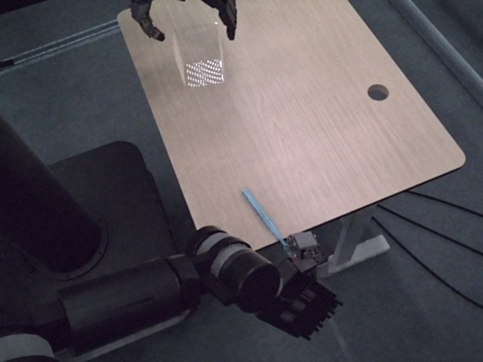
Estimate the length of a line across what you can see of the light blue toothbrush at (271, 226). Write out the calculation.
Physical size: about 18.4 cm
Edges: (243, 189), (294, 257)
Size in the image = sqrt((294 - 243)^2 + (257 - 189)^2) = 85 px
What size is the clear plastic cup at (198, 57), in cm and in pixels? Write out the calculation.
Physical size: about 14.1 cm
Edges: (194, 25), (203, 85)
Size in the image = sqrt((203 - 194)^2 + (85 - 25)^2) = 61 px
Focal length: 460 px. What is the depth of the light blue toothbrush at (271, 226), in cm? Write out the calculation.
Distance = focal length * physical size / size in the image = 460 * 18.4 / 85 = 99.6 cm
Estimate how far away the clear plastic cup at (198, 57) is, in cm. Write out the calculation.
Distance = focal length * physical size / size in the image = 460 * 14.1 / 61 = 106.3 cm
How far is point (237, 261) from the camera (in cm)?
56.8
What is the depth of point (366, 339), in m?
1.417
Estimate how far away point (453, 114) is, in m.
1.780
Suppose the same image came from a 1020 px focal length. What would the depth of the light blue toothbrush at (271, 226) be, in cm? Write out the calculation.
Distance = focal length * physical size / size in the image = 1020 * 18.4 / 85 = 220.8 cm
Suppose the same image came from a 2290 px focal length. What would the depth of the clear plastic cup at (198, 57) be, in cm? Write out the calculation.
Distance = focal length * physical size / size in the image = 2290 * 14.1 / 61 = 529.3 cm
